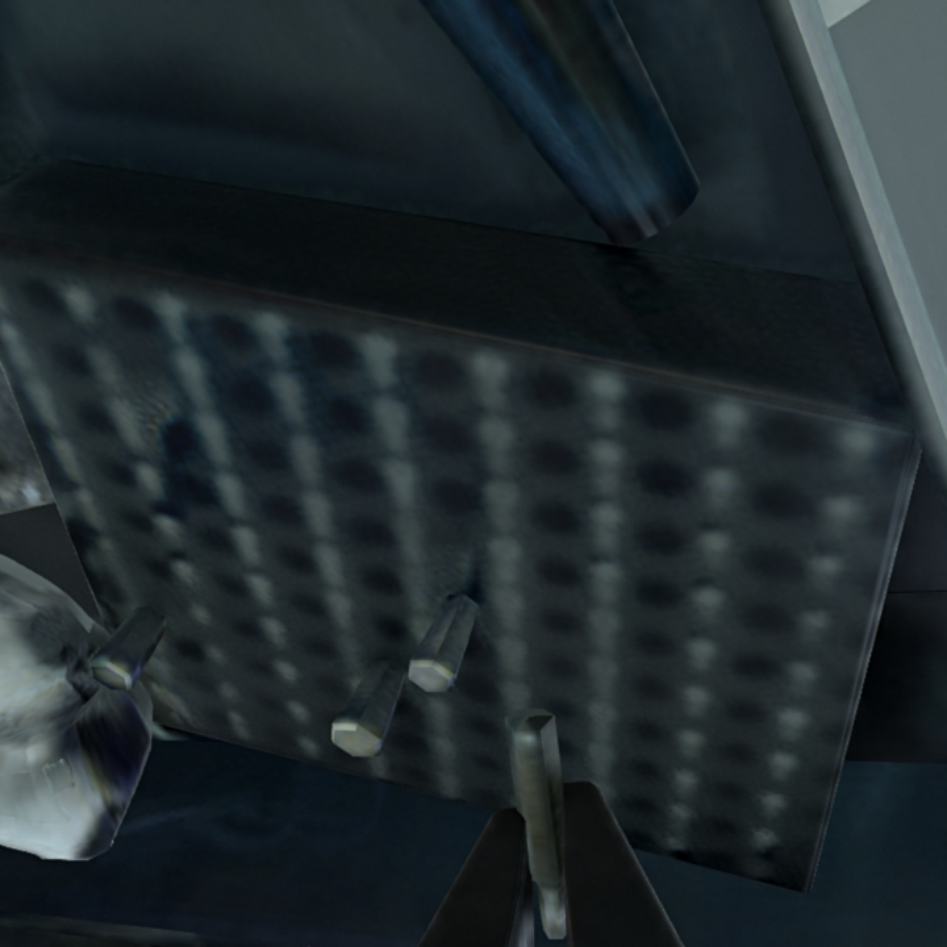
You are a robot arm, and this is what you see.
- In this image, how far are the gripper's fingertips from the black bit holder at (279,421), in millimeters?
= 51
